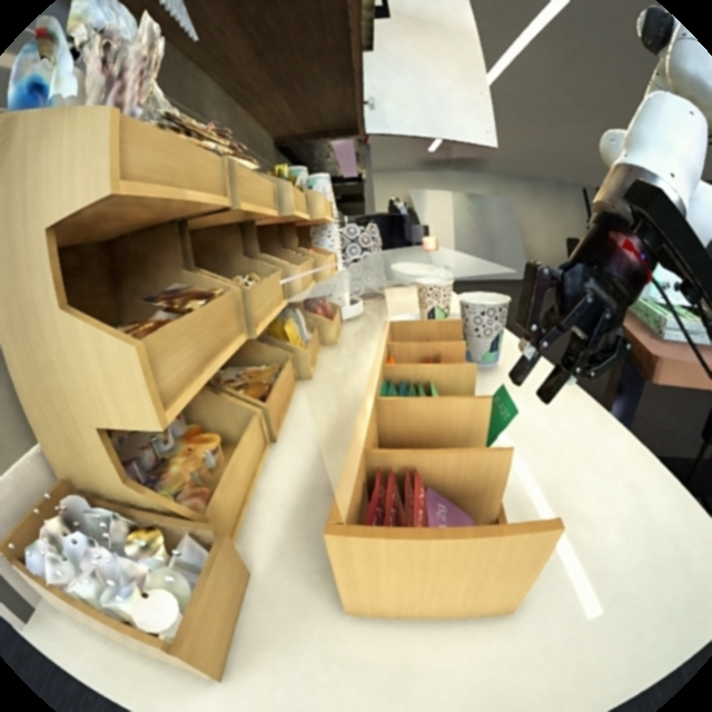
So how much further back is the wooden rack at <218, 244> than the red tea bags at <392, 510>, then? Answer in cm.

25.2 cm

Checking: how far is point <235, 406> from the tea bag box at <455, 437>? Answer in cm.

22.7 cm

If I'm looking through this camera, how far away is the tea bag box at <455, 437>? Answer in cm.

26.0 cm

